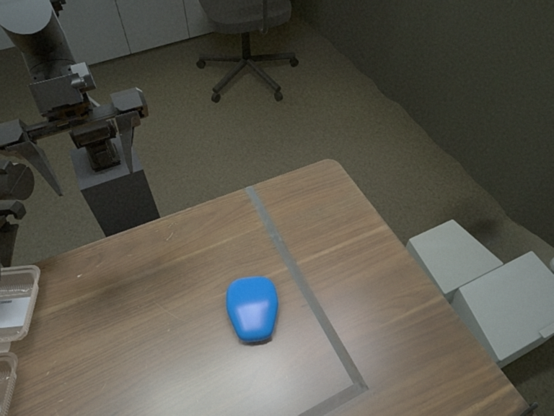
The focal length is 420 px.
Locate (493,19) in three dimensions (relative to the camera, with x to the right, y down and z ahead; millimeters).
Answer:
(888, -773, 1735)

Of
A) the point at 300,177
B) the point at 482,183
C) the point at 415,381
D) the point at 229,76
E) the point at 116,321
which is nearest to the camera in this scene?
the point at 415,381

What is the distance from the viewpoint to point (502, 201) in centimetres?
197.6

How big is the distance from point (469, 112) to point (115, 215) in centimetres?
170.8

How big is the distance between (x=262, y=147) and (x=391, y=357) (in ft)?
5.495

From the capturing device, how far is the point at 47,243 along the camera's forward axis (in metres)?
1.874

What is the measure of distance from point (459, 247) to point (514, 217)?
1.957 ft

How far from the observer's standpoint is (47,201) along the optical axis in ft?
6.634

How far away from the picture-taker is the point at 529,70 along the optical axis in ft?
5.454

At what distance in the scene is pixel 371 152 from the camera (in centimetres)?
222.9

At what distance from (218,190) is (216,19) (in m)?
0.870

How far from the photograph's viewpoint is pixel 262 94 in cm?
253.2

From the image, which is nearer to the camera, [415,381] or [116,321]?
[415,381]

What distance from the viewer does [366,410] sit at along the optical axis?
25.45 inches

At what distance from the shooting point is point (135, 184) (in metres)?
0.984

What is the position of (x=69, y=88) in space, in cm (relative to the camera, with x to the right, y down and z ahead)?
(-23.1, -13.3, 47.3)

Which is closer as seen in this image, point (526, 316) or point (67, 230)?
point (526, 316)
